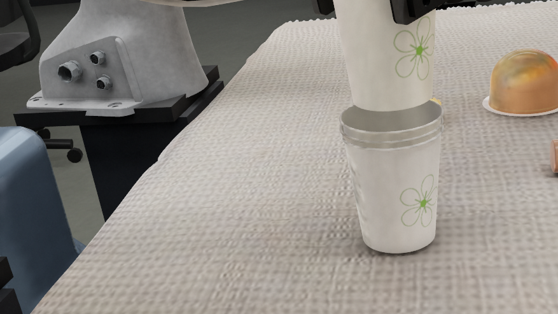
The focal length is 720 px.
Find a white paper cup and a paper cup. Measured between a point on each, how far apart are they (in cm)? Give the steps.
White paper cup: at (383, 173), depth ~ 46.8 cm
Paper cup: at (412, 140), depth ~ 45.5 cm
Offset across the image ~ 2.7 cm
Depth offset = 46.8 - 45.5 = 1.3 cm
Distance = sqrt(offset across the image**2 + depth offset**2) = sqrt(2.7**2 + 1.3**2) = 3.0 cm
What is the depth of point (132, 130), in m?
0.857
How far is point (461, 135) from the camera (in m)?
0.685
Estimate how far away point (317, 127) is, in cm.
75.1
